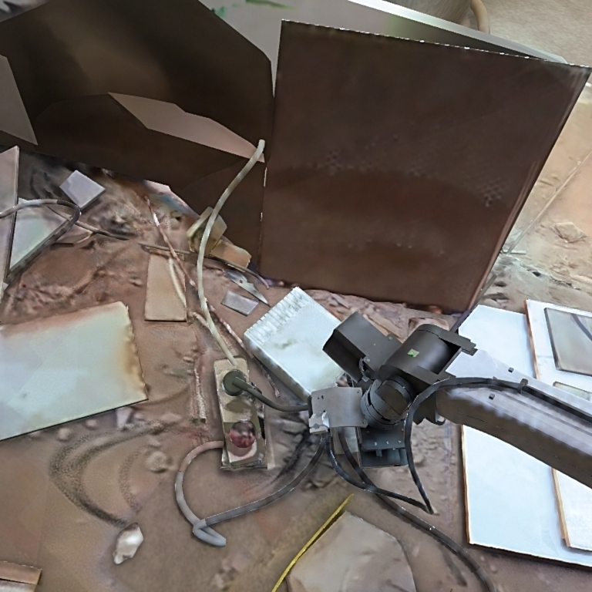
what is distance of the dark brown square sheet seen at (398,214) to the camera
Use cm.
65.8 cm
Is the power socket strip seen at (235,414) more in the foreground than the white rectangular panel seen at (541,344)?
yes
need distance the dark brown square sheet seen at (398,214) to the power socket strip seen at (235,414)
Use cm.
40.2 cm
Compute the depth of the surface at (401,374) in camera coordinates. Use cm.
38.8 cm
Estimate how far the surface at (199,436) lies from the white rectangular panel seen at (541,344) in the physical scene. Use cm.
60.2 cm
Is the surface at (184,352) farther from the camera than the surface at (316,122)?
yes
